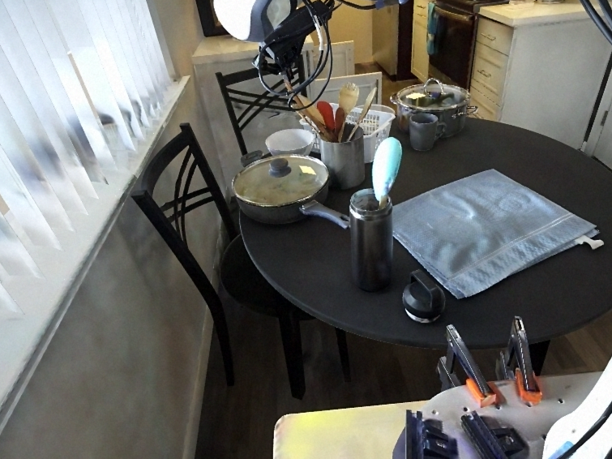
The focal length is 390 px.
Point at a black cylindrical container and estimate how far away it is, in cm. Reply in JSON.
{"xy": [374, 263], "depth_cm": 76.6}
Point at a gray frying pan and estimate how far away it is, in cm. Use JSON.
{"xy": [286, 213], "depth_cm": 99.9}
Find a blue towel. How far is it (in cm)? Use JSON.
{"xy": [481, 226], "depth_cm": 94.6}
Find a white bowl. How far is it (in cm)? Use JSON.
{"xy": [280, 139], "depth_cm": 131.6}
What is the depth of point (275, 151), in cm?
120.5
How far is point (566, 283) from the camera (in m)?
0.792
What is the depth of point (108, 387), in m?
0.863
